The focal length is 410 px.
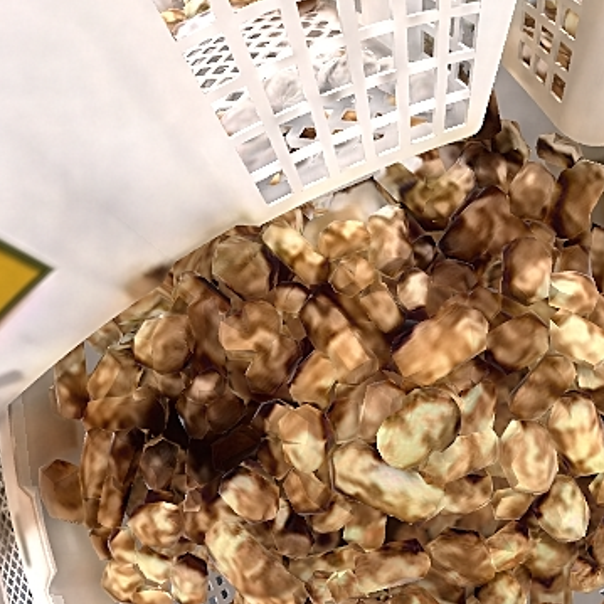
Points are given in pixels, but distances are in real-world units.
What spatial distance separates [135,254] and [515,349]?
15.4 centimetres

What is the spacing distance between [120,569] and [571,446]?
0.711 feet

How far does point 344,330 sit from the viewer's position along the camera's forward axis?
20.5 cm

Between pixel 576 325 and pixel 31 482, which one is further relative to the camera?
pixel 31 482

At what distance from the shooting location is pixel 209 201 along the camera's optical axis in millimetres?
140

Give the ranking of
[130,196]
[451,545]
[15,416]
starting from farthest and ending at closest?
[15,416], [451,545], [130,196]

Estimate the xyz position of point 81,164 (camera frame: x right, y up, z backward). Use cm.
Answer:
(-6.1, 4.0, -10.1)

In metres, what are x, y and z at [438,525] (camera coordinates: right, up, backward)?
(0.065, -0.109, -0.173)

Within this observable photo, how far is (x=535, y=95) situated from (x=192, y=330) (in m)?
0.206

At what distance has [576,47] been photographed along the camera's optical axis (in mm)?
120

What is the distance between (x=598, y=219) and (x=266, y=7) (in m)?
0.207

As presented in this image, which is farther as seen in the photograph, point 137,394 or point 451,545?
point 137,394

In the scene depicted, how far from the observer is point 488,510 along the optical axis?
0.572ft

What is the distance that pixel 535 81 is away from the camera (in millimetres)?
161

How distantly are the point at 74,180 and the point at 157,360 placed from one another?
0.110 meters

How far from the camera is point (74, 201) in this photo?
4.24 inches

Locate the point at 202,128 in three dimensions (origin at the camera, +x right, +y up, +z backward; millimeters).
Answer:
(-28, 48, -107)

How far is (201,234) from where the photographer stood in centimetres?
15.3

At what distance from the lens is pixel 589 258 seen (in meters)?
0.170

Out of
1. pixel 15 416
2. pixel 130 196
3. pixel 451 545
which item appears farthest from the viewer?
pixel 15 416

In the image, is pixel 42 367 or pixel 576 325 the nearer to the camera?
pixel 576 325

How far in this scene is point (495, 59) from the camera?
0.377 feet

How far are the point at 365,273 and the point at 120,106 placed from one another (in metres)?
0.132
